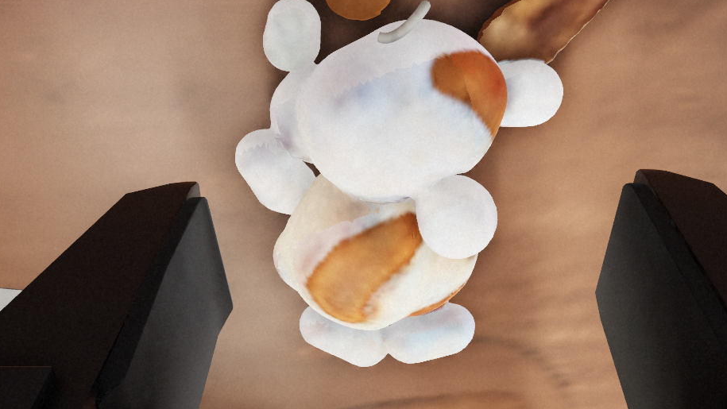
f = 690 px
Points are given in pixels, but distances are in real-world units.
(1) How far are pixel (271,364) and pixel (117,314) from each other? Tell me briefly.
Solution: Roughly 9.3 cm.
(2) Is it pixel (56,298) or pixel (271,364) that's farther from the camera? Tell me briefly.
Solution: The more distant is pixel (271,364).
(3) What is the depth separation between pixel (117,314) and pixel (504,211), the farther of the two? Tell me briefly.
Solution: By about 7.0 cm.
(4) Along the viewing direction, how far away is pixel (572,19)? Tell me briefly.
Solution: 11.0 cm or so.
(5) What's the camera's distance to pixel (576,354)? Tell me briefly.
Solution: About 15.1 cm from the camera.
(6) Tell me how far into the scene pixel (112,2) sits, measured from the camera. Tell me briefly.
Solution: 11.9 cm or so.
